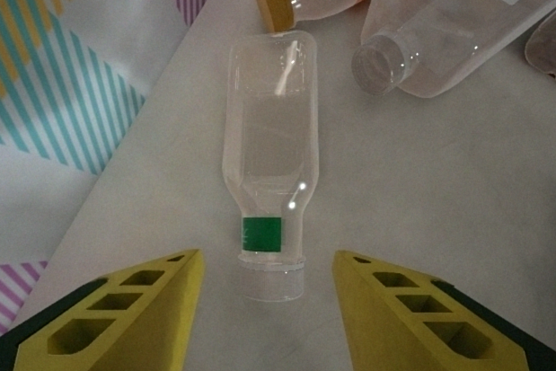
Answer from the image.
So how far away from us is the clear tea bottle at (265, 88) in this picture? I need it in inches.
5
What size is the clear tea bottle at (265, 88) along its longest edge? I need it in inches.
6
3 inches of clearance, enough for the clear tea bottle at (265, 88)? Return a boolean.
True
